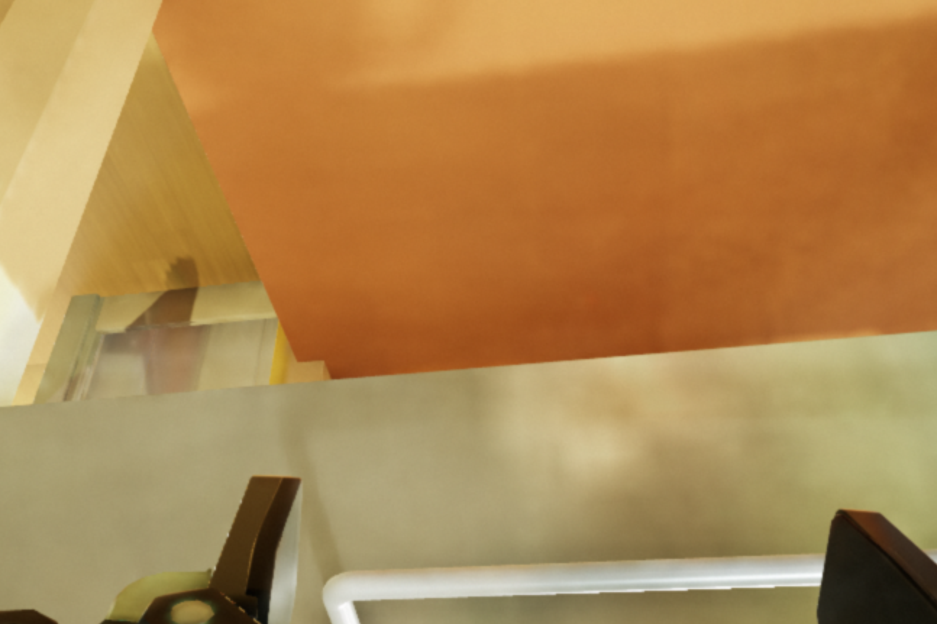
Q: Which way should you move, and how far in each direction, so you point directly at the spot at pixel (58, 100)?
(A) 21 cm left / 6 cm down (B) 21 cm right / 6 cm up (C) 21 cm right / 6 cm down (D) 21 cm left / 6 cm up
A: D
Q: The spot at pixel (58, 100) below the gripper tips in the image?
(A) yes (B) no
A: B
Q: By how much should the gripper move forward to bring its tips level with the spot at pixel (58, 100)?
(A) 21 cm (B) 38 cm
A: B
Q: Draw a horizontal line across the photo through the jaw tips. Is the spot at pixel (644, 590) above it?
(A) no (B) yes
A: A
